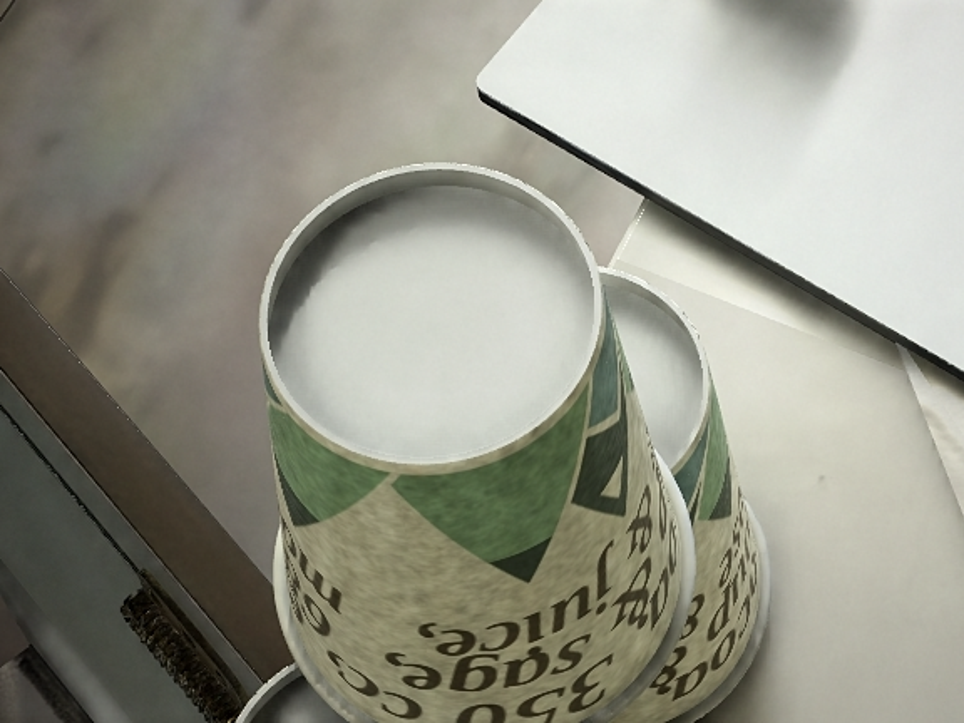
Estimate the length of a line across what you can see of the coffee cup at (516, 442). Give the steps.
True span ≈ 7.2 cm
Opposite edges: (273, 456), (649, 435)
Apparent span = √((649 - 273)² + (456 - 435)²) = 377 px
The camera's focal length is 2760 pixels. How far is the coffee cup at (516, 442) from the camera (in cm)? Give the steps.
Distance from the camera = focal length · true span / apparent span = 2760 · 7.2 / 377 = 52.7 cm
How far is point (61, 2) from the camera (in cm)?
185.2
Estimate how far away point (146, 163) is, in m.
1.791
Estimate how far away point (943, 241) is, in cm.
74.3
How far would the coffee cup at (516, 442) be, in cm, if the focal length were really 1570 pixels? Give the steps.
Distance from the camera = focal length · true span / apparent span = 1570 · 7.2 / 377 = 30.0 cm
